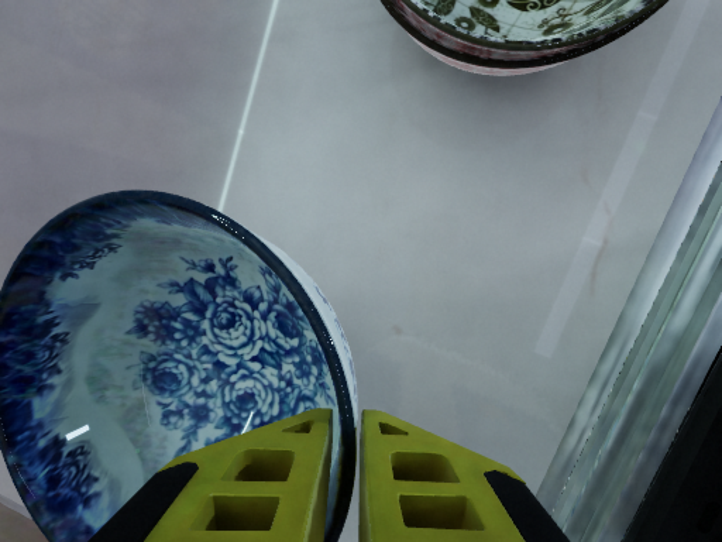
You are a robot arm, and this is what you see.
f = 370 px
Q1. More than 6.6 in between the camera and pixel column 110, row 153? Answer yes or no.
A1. yes

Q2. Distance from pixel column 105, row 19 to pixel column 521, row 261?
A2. approximately 10.8 in

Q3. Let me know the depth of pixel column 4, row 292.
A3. approximately 4.2 in

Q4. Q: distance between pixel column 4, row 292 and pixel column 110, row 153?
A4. approximately 5.9 in

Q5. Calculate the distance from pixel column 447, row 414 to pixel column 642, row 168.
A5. approximately 6.1 in

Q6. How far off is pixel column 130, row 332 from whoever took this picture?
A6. approximately 5.4 in

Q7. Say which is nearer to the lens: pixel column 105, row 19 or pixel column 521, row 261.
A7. pixel column 521, row 261

